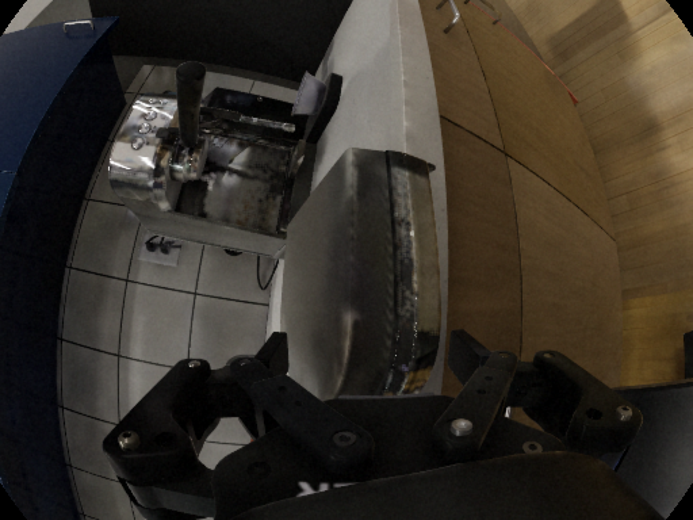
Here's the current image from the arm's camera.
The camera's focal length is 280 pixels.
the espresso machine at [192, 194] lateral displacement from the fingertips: left 25.3 centimetres
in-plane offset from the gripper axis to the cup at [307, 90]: left 7.4 centimetres, up 29.5 centimetres
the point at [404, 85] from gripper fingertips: 20.2 centimetres
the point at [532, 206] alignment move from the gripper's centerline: right 23.7 centimetres, up 10.3 centimetres
